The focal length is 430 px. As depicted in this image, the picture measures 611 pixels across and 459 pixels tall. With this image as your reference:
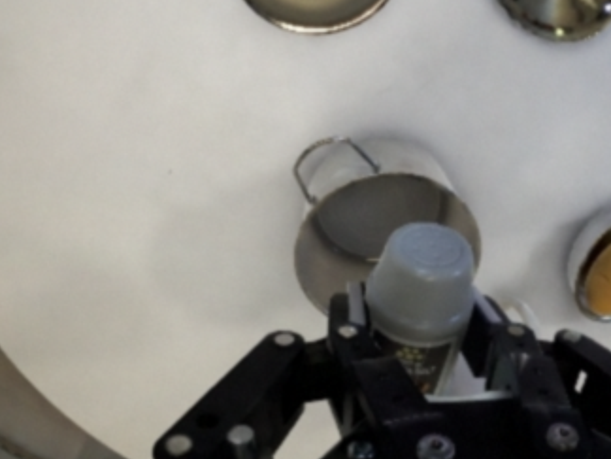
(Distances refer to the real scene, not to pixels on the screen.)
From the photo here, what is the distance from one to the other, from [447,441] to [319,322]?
0.256 meters

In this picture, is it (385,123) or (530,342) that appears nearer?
(530,342)

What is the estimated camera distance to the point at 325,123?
0.246m

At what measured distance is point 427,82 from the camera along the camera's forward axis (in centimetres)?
22.8

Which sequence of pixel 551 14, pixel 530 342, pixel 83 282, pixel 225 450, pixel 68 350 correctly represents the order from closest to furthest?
pixel 225 450 → pixel 530 342 → pixel 551 14 → pixel 83 282 → pixel 68 350

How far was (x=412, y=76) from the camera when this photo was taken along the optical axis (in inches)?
8.96

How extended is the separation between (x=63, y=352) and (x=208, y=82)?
0.303m

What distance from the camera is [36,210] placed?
11.36 inches

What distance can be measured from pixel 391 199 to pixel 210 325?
0.568 ft

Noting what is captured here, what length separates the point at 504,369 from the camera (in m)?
0.100

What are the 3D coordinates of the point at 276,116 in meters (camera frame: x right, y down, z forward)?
(-0.018, -0.066, 0.245)

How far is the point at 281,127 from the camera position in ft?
0.815

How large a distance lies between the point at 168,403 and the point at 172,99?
292 millimetres

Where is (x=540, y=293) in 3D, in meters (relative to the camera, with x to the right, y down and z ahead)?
(0.181, 0.049, 0.293)

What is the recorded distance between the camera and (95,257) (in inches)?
12.01

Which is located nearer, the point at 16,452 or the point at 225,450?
the point at 225,450

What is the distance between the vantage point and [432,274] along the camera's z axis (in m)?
0.120

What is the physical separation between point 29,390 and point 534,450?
1.404 meters

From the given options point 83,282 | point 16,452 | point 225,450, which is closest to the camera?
point 225,450

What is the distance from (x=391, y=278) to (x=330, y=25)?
15.4 cm

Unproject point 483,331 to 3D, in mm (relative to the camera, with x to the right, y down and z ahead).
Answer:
(57, 33, 127)

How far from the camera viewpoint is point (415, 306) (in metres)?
0.125

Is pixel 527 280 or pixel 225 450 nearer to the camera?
pixel 225 450
